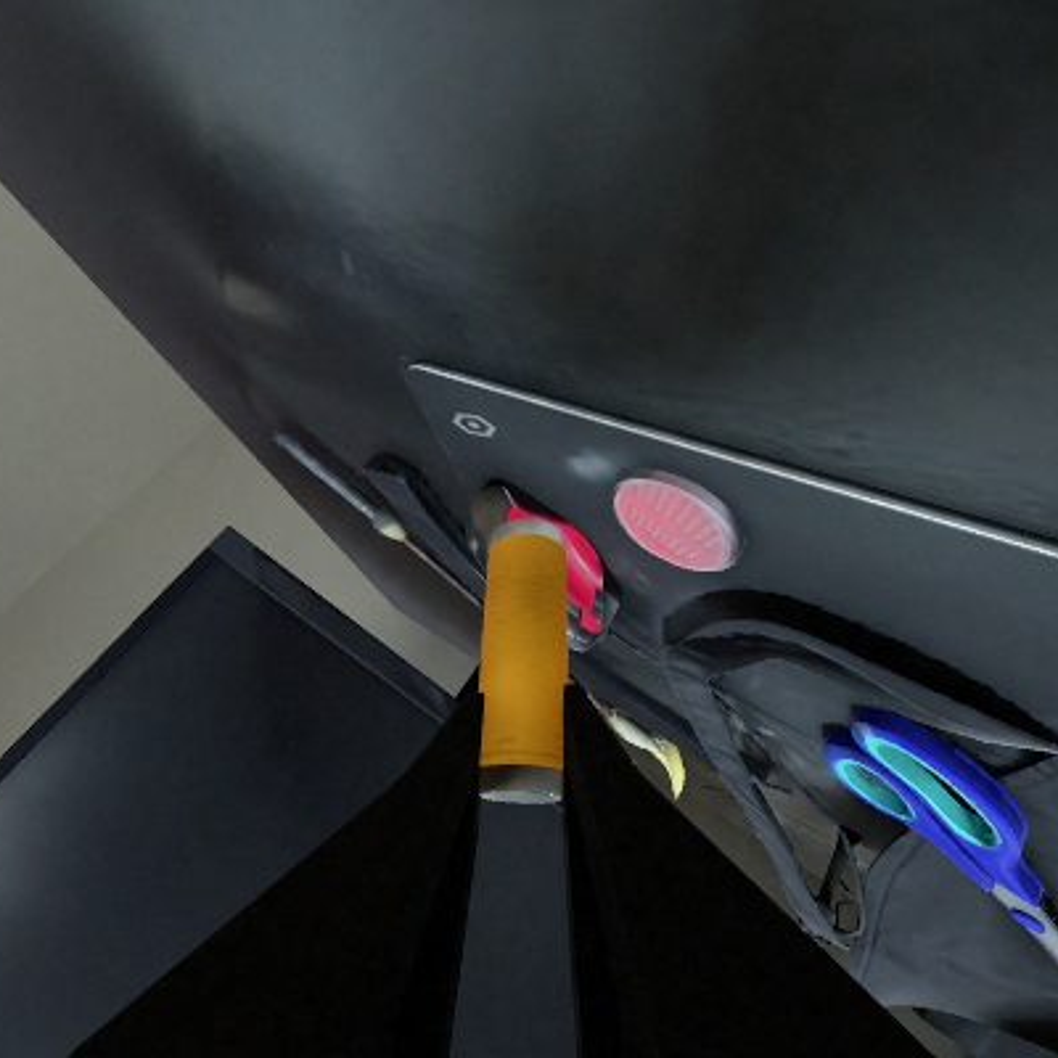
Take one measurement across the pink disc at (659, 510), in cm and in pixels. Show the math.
Real size ≈ 5.4 cm
Edge pixels: (611, 486), (742, 552)
Size in the image = √((742 − 611)² + (552 − 486)²) = 147 px
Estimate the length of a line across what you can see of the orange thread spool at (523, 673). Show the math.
Real size ≈ 5.9 cm
Edge pixels: (523, 519), (523, 804)
Size in the image = 804 − 519 = 285 px
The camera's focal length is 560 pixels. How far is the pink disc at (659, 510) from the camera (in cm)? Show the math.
Distance = focal length × real size ÷ size in the image = 560 × 5.4 ÷ 147 = 20.6 cm
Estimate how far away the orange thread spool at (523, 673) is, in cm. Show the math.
Distance = focal length × real size ÷ size in the image = 560 × 5.9 ÷ 285 = 11.6 cm
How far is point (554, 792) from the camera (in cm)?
9.9
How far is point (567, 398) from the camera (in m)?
0.211
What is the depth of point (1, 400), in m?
1.148
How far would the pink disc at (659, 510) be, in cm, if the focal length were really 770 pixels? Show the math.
Distance = focal length × real size ÷ size in the image = 770 × 5.4 ÷ 147 = 28.3 cm
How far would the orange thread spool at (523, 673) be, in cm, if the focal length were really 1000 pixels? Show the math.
Distance = focal length × real size ÷ size in the image = 1000 × 5.9 ÷ 285 = 20.7 cm
